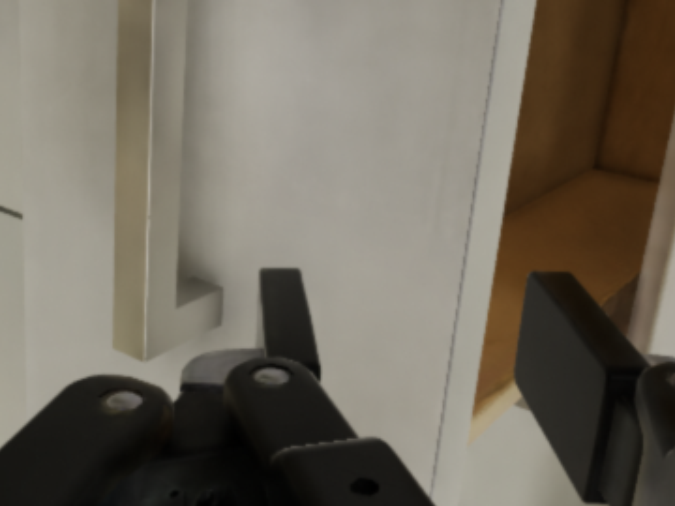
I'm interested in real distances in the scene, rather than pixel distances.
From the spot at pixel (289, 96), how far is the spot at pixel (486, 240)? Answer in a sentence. I'd say 0.060 meters.
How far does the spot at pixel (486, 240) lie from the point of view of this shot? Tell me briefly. 0.236 meters from the camera.
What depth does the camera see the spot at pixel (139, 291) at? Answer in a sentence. It's roughly 0.244 meters from the lens.
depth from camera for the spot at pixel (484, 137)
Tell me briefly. 0.218 meters or so.
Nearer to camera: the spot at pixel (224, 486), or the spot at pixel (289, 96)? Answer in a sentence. The spot at pixel (224, 486) is nearer the lens.
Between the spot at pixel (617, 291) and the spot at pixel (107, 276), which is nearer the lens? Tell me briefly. the spot at pixel (107, 276)
